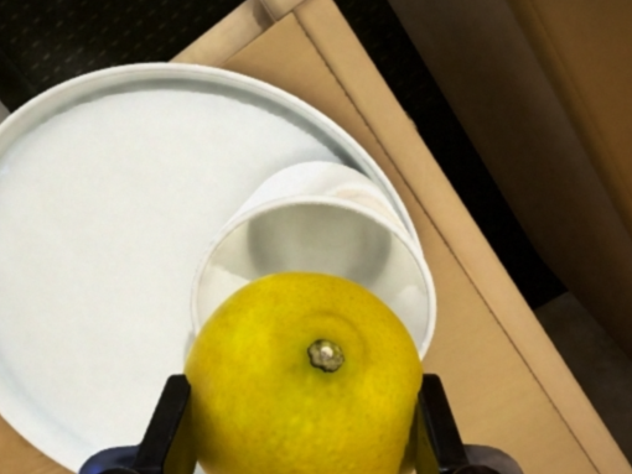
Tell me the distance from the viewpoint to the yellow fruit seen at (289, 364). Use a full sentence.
Along the camera's viewing axis, the yellow fruit seen at (289, 364) is 13.1 cm out.
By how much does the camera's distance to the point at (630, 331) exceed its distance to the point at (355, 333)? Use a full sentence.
From the viewpoint, the point at (630, 331) is farther than the point at (355, 333) by approximately 44.9 cm.
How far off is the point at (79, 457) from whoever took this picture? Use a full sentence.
The point at (79, 457) is at a depth of 36.4 cm.
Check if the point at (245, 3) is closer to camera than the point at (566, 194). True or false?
True.
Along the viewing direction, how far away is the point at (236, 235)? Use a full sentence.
The point at (236, 235) sits 26.9 cm from the camera.
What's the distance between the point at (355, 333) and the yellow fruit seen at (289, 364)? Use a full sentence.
The estimated distance from the yellow fruit seen at (289, 364) to the point at (355, 333) is 1.7 cm.
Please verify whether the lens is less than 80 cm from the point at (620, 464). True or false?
True.
